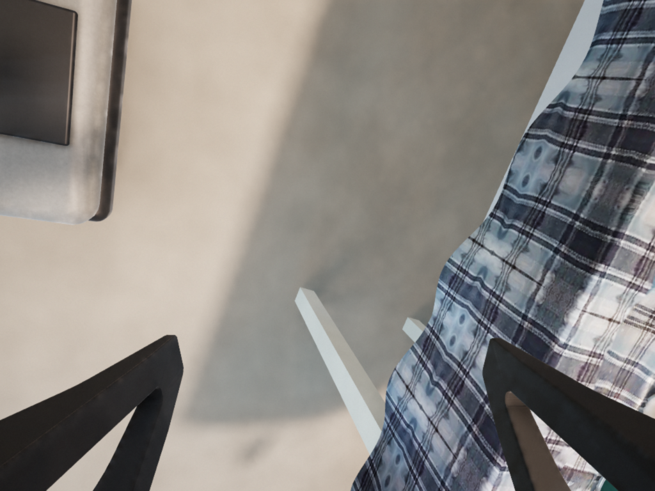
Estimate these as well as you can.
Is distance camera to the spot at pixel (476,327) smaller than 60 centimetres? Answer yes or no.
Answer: Yes
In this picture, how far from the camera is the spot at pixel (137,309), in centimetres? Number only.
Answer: 93.9
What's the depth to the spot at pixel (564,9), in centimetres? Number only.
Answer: 102.7
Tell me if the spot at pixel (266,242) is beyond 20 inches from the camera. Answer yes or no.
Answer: Yes
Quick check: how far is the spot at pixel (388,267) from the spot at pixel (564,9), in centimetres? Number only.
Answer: 80.7
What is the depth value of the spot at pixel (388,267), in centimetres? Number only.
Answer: 109.2
